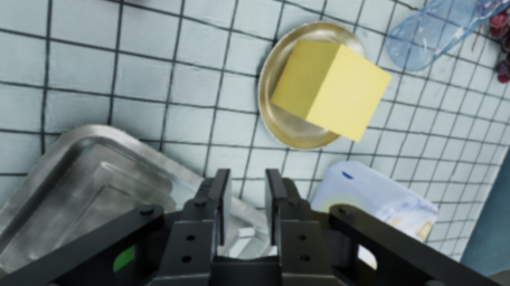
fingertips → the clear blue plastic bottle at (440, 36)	0.277 m
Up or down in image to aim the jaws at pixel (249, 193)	down
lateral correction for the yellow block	0.069 m to the right
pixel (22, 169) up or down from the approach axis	down
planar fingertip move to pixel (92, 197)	0.142 m to the left, 0.055 m down
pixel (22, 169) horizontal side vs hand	left
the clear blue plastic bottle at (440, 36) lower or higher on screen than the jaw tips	higher
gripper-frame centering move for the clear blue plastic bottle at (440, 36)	0.198 m to the right, 0.091 m up
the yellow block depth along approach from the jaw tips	0.106 m
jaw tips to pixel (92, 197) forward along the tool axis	0.110 m
